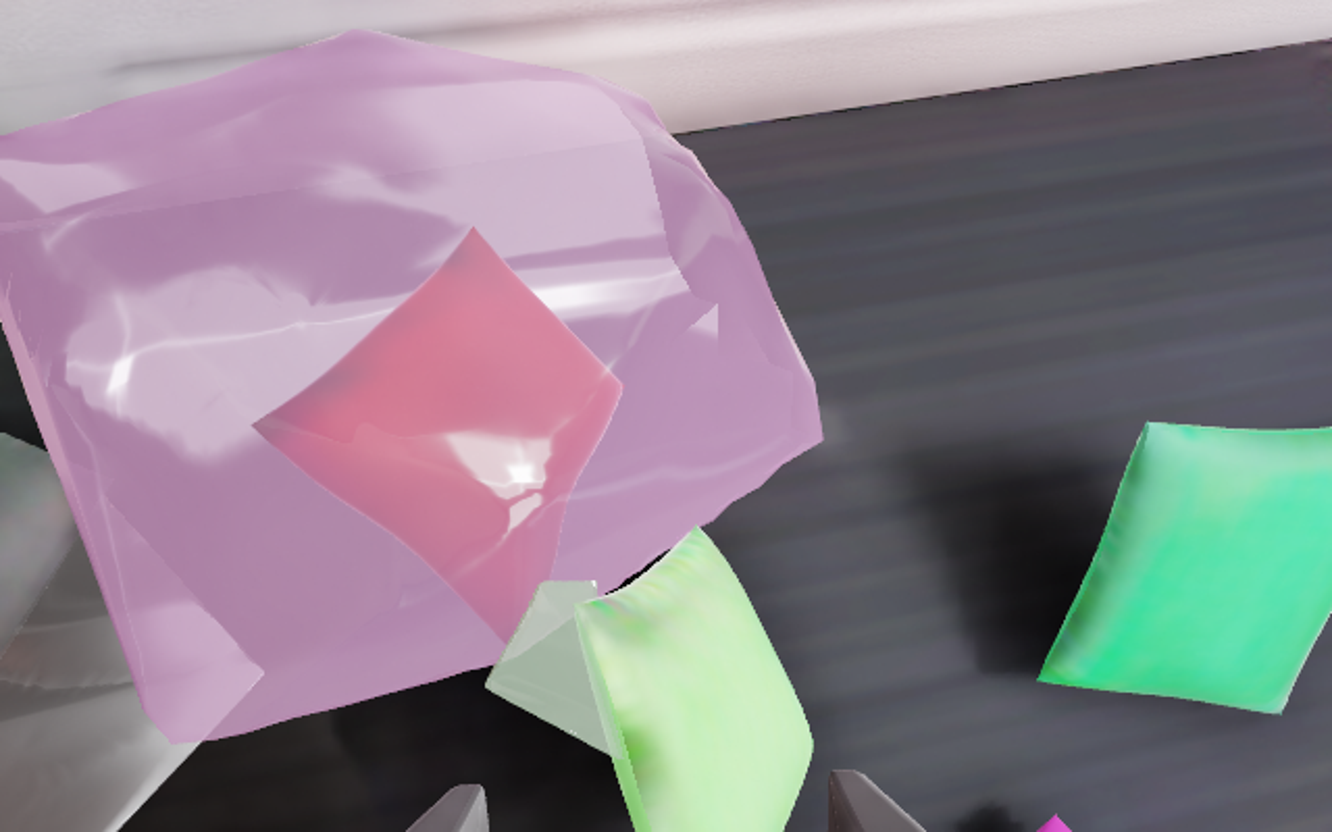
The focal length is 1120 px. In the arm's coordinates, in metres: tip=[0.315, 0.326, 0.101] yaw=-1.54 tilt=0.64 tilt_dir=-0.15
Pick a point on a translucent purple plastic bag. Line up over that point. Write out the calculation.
Translucent purple plastic bag: at (404, 352)
Going straight down, the gripper lands at: (599, 782)
Gap right in the image ≈ -0.032 m
Gap up in the image ≈ 0.067 m
Image right, in the arm's axes = (cos(yaw), sin(yaw)) = (cos(-1.54), sin(-1.54)) = (0.031, -1.000)
Image up, in the arm's axes = (-sin(yaw), cos(yaw)) = (1.000, 0.031)
Move = gap right · image right + gap up · image up = -0.032 · (0.031, -1.000) + 0.067 · (1.000, 0.031) = (0.066, 0.034) m
Target = tip + move = (0.315, 0.326) + (0.066, 0.034) = (0.381, 0.360) m
Distance to move = √(0.066² + 0.034²) = 0.074 m
Lined up already (within 0.02 m)? 0.074 ≥ 0.02, so no
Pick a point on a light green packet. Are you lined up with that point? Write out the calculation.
Light green packet: at (716, 677)
Going straight down, the gripper lands at: (599, 782)
Gap right in the image ≈ 0.015 m
Gap up in the image ≈ 0.017 m
Image right, in the arm's axes = (cos(yaw), sin(yaw)) = (cos(-1.54), sin(-1.54)) = (0.031, -1.000)
Image up, in the arm's axes = (-sin(yaw), cos(yaw)) = (1.000, 0.031)
Move = gap right · image right + gap up · image up = 0.015 · (0.031, -1.000) + 0.017 · (1.000, 0.031) = (0.017, -0.014) m
Target = tip + move = (0.315, 0.326) + (0.017, -0.014) = (0.332, 0.312) m
Distance to move = √(0.017² + (-0.014)²) = 0.022 m
Lined up (within 0.02 m)? 0.022 ≥ 0.02, so no
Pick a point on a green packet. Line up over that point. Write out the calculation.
Green packet: at (1231, 593)
Going straight down, the gripper lands at: (599, 782)
Gap right in the image ≈ 0.099 m
Gap up in the image ≈ 0.026 m
Image right, in the arm's axes = (cos(yaw), sin(yaw)) = (cos(-1.54), sin(-1.54)) = (0.031, -1.000)
Image up, in the arm's axes = (-sin(yaw), cos(yaw)) = (1.000, 0.031)
Move = gap right · image right + gap up · image up = 0.099 · (0.031, -1.000) + 0.026 · (1.000, 0.031) = (0.029, -0.098) m
Target = tip + move = (0.315, 0.326) + (0.029, -0.098) = (0.344, 0.228) m
Distance to move = √(0.029² + (-0.098)²) = 0.102 m
Lined up already (within 0.02 m)? 0.102 ≥ 0.02, so no
